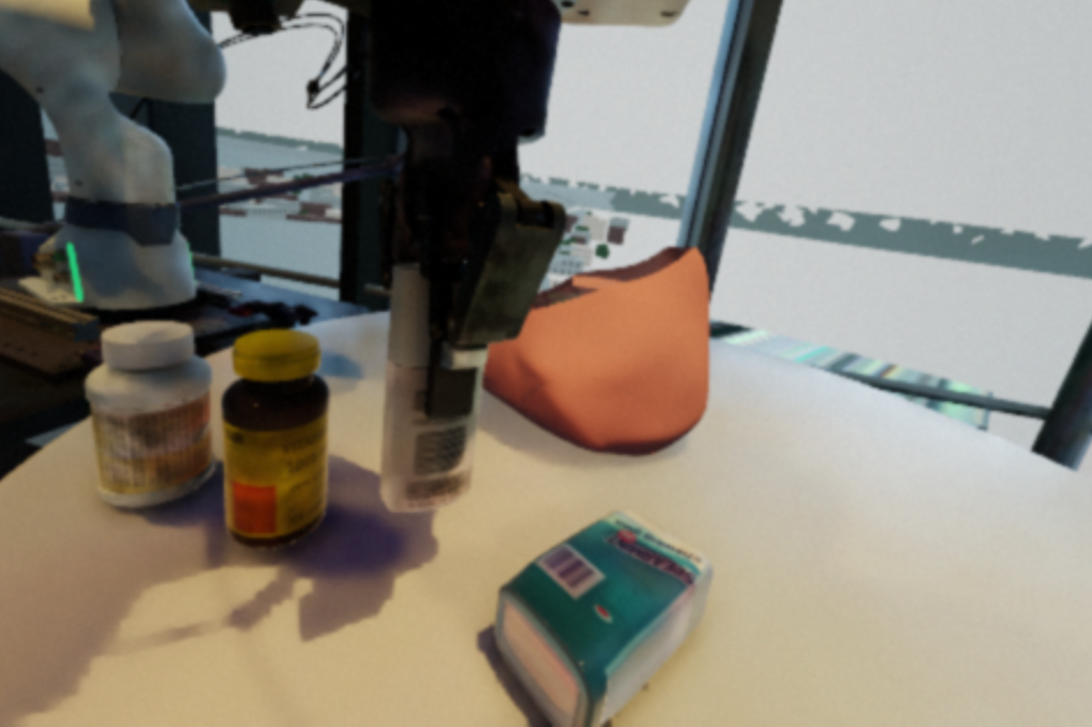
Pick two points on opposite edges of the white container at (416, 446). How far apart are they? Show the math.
Actual size ≈ 4.5 cm
Endpoints: (383, 434), (475, 443)
Size in pixels = √((475 − 383)² + (443 − 434)²) = 92 px
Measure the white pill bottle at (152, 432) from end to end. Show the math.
Actual size ≈ 7.6 cm
Endpoints: (147, 369), (158, 502)
Size in pixels = √((158 − 147)² + (502 − 369)²) = 133 px
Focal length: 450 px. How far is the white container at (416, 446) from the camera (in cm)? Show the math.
Distance = focal length × actual size ÷ size in pixels = 450 × 4.5 ÷ 92 = 22.0 cm
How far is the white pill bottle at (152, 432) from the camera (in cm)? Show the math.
Distance = focal length × actual size ÷ size in pixels = 450 × 7.6 ÷ 133 = 25.7 cm
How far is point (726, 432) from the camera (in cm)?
43.6
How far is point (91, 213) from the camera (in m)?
0.569
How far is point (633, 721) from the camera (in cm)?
17.8
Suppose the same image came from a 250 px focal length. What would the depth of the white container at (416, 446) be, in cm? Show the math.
Distance = focal length × actual size ÷ size in pixels = 250 × 4.5 ÷ 92 = 12.2 cm
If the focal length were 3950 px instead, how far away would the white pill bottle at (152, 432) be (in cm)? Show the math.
Distance = focal length × actual size ÷ size in pixels = 3950 × 7.6 ÷ 133 = 225.7 cm
